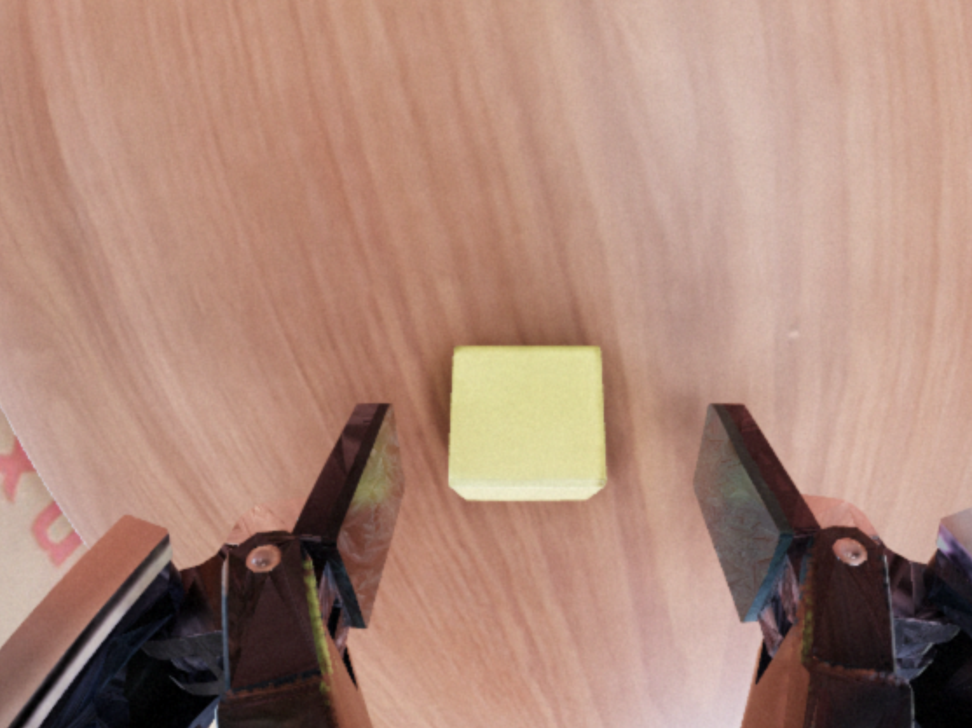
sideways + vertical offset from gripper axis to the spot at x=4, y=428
7.8 in left and 0.6 in down, then it's aligned.
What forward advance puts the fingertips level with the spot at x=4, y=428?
0.4 in.
